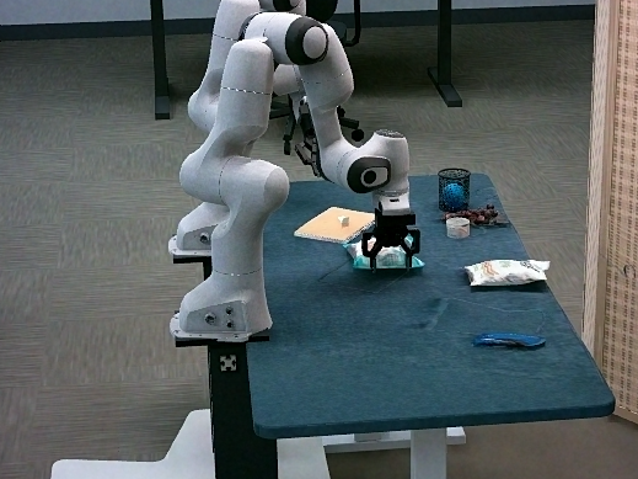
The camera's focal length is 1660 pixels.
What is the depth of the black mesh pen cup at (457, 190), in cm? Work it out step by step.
Real size ≈ 7.9 cm
Endpoints: (439, 190), (469, 190)
Size in the image = 469 - 439 = 30 px
Distance = focal length × real size / size in the image = 1660 × 7.9 / 30 = 437.1 cm
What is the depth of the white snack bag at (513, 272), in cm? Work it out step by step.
Real size ≈ 18.4 cm
Endpoints: (467, 272), (544, 272)
Size in the image = 544 - 467 = 77 px
Distance = focal length × real size / size in the image = 1660 × 18.4 / 77 = 396.7 cm
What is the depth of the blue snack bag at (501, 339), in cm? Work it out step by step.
Real size ≈ 14.5 cm
Endpoints: (475, 338), (543, 343)
Size in the image = √((543 - 475)² + (343 - 338)²) = 68 px
Distance = focal length × real size / size in the image = 1660 × 14.5 / 68 = 354.0 cm
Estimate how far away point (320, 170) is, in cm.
385.6
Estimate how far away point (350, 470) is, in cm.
459.6
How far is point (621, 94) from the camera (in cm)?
452.4
